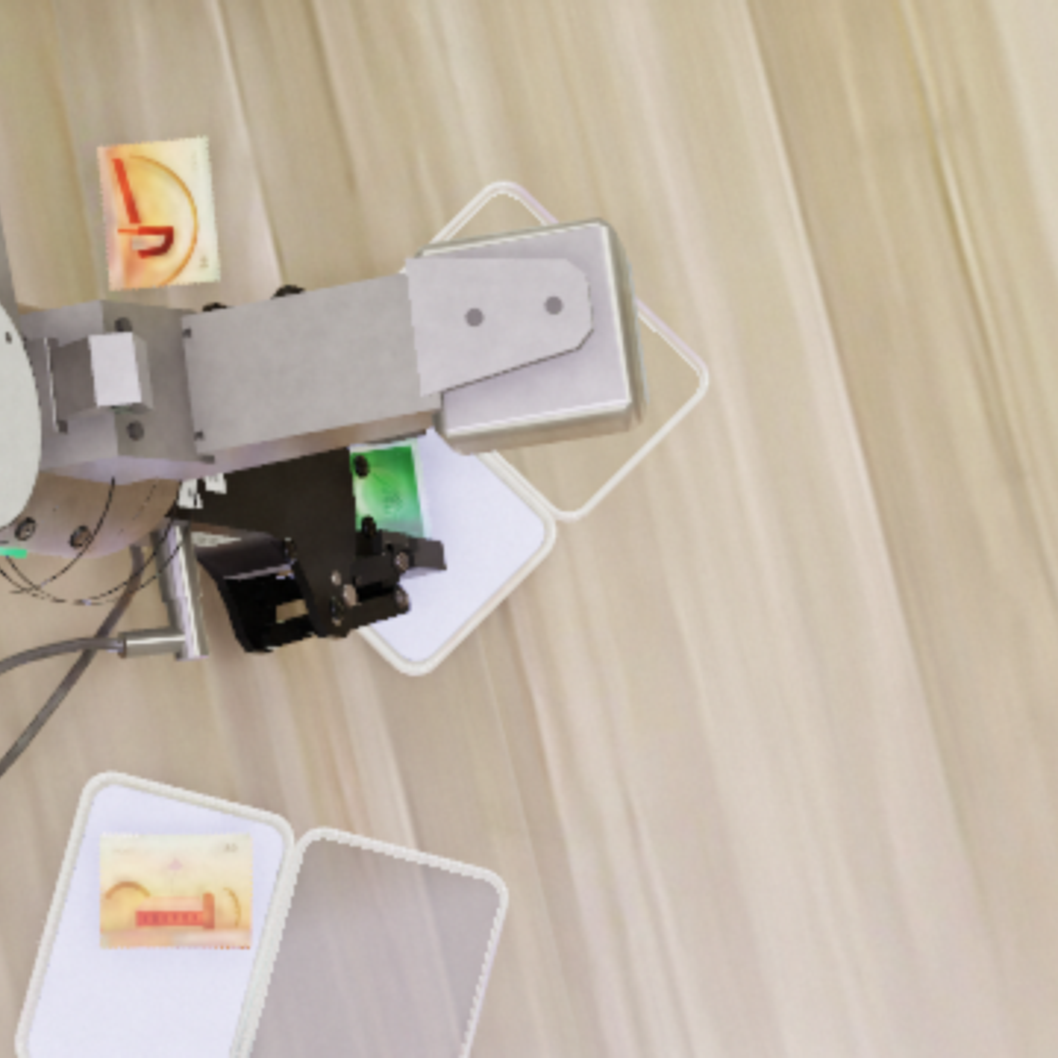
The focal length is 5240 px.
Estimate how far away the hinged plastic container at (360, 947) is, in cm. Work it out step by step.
Physical size: about 11.7 cm
Edges: (50, 910), (484, 1005)
Size in the image = sqrt((484 - 50)^2 + (1005 - 910)^2) = 444 px
Distance from the camera = focal length * physical size / size in the image = 5240 * 11.7 / 444 = 138.1 cm
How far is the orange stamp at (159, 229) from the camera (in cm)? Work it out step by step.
Physical size: about 3.9 cm
Edges: (152, 144), (165, 284)
Size in the image = sqrt((165 - 152)^2 + (284 - 144)^2) = 141 px
Distance from the camera = focal length * physical size / size in the image = 5240 * 3.9 / 141 = 144.9 cm
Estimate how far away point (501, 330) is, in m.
1.17
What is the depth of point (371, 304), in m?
1.18
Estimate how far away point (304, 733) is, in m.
1.39
